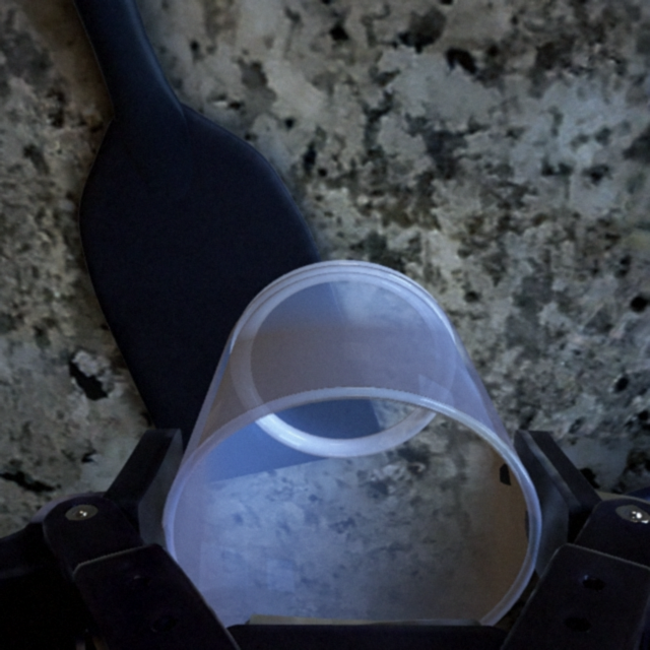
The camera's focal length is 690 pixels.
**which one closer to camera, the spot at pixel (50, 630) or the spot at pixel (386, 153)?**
The spot at pixel (50, 630)

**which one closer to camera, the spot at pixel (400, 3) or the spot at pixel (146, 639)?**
The spot at pixel (146, 639)

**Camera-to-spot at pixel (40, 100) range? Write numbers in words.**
Two hundred fifty-four millimetres

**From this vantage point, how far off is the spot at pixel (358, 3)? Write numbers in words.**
Two hundred thirty-seven millimetres

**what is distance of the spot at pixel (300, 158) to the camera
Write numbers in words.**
Two hundred sixty-one millimetres

